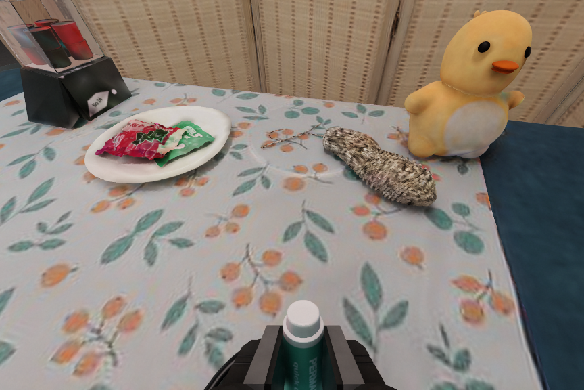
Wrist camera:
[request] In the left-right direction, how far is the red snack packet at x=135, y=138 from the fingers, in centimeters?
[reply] Left 25.8cm
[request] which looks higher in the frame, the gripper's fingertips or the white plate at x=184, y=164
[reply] The white plate at x=184, y=164
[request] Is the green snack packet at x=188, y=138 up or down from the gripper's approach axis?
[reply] Up
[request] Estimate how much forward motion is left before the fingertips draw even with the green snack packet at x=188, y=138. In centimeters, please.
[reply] 27.8cm
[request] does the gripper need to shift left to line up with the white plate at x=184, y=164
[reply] Yes
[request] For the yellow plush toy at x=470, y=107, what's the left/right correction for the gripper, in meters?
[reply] Right 0.222m
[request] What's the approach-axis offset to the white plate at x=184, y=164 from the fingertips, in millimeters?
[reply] 257mm
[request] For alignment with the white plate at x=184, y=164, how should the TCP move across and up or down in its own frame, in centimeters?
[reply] Left 17.7cm, then up 14.2cm
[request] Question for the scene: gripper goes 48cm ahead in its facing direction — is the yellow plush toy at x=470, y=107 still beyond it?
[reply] No
